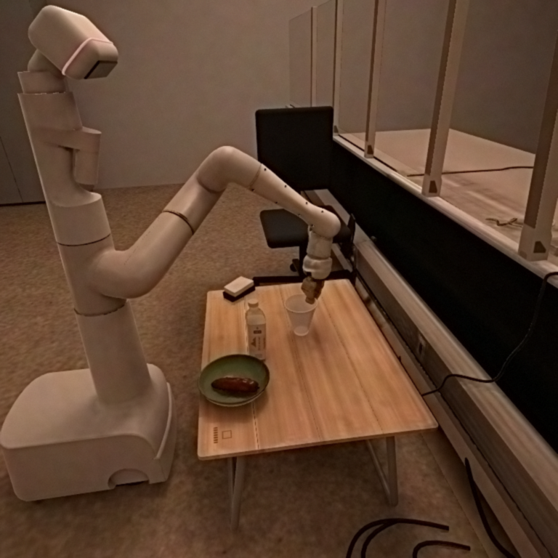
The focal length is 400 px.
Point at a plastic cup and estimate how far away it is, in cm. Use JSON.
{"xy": [297, 316], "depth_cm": 131.7}
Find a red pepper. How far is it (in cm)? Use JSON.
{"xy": [252, 385], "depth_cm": 112.9}
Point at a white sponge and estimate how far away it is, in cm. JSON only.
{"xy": [238, 288], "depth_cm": 159.5}
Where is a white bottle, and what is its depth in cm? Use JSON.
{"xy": [253, 320], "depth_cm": 120.9}
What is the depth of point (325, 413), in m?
1.090
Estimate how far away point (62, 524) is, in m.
1.299
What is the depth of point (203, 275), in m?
2.754
